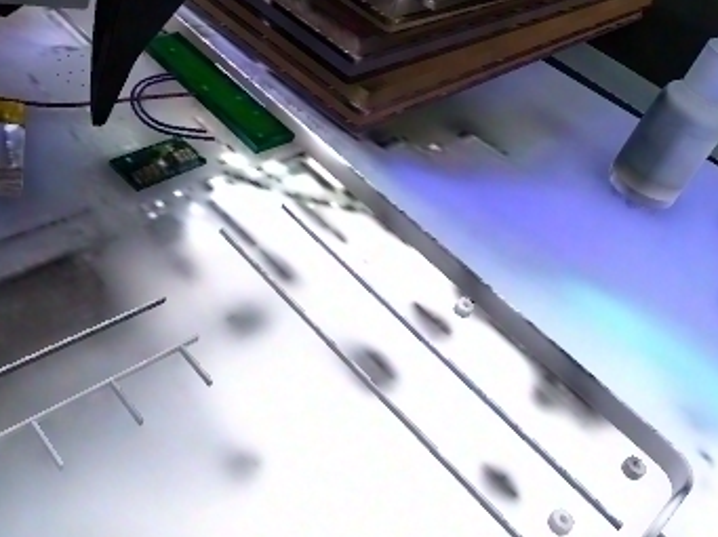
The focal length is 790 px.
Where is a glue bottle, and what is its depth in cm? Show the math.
Pixel: (689, 127)
Edges: (632, 202), (702, 97)
Size in the image = √((702 - 632)² + (202 - 97)²) = 126 px
Real size ≈ 5.0 cm
Depth = focal length × real size / size in the image = 790 × 5.0 / 126 = 31.3 cm
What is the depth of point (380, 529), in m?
0.168
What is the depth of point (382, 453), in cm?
18.2
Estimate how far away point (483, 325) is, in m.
0.224
